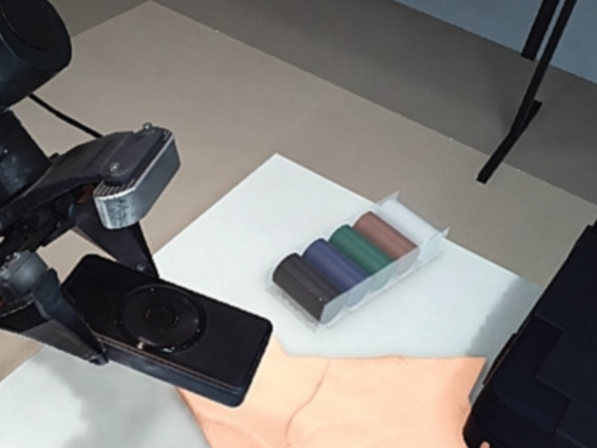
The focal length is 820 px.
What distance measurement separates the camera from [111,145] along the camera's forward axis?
1.574 feet

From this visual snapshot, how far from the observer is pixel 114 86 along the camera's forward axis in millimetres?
2390

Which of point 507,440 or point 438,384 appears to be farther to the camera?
point 438,384

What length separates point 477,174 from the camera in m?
2.399

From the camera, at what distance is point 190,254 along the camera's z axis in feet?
2.755

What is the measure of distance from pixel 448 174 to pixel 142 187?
6.530ft

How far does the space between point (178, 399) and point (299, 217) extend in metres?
0.285

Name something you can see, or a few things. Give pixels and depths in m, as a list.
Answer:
- black power bank (167, 326): 0.532 m

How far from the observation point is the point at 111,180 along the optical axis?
0.445 metres

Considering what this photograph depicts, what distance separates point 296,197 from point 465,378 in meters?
0.289

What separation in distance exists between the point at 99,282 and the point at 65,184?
10.6 cm

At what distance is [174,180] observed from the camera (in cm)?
211.7

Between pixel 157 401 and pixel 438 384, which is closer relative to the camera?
pixel 157 401

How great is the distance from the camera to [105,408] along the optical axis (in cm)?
68.3

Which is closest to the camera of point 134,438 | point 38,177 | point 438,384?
point 38,177

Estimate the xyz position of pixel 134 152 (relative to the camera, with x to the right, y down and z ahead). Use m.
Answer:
(-0.095, -0.041, 0.466)

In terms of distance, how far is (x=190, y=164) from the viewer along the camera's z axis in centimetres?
218.0

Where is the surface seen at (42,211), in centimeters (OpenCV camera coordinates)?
(-15.2, -0.7, 47.9)
